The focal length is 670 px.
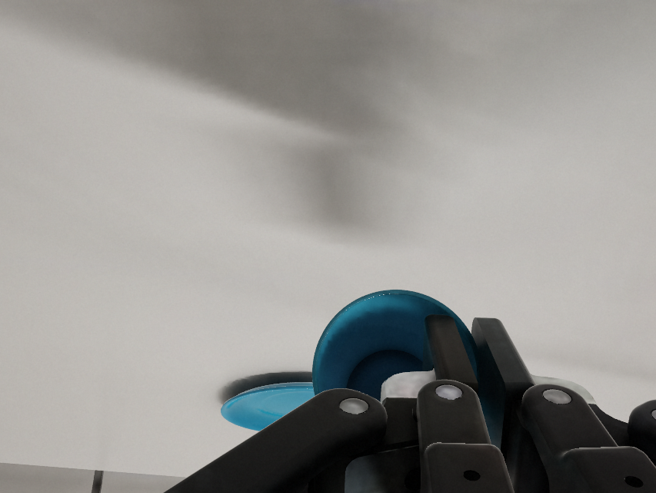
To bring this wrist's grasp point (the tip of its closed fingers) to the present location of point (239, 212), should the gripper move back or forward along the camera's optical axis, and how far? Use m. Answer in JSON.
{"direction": "forward", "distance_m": 0.060}

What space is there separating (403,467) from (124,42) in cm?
11.8

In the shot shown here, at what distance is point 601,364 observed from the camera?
1.186 ft

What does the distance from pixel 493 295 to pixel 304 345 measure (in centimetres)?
10.1

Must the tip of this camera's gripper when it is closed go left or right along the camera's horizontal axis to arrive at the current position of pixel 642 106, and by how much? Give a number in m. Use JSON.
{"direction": "right", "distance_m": 0.054}

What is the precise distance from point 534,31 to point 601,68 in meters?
0.024

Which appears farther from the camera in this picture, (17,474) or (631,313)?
(17,474)

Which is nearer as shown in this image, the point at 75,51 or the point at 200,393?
the point at 75,51

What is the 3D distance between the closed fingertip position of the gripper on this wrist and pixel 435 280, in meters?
0.106

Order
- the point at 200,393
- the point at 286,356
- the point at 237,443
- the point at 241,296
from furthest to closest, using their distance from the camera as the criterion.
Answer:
the point at 237,443 → the point at 200,393 → the point at 286,356 → the point at 241,296

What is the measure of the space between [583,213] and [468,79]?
0.272ft

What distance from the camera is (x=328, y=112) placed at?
18.5 centimetres

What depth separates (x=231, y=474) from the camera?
10.0 cm

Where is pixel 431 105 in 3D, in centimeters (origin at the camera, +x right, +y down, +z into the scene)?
(2.9, -3.9, 18.3)

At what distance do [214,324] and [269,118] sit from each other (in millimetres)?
149

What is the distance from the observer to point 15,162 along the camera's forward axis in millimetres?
206

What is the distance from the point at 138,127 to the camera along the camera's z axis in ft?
0.628

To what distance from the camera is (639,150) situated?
0.200 m

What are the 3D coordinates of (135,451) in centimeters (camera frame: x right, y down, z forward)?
(-15.1, 16.1, 52.8)

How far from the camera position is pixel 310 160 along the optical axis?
0.204 meters

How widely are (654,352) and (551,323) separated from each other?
76mm

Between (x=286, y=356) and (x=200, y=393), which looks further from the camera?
(x=200, y=393)

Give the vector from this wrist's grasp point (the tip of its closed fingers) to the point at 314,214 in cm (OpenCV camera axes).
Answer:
(-3.8, -3.7, 6.1)

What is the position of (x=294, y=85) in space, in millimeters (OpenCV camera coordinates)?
(-9, -43, 176)

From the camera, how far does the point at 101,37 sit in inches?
6.41

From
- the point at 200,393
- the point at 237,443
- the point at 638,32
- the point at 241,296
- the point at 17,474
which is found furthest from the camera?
the point at 17,474

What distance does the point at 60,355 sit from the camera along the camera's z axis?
347 millimetres
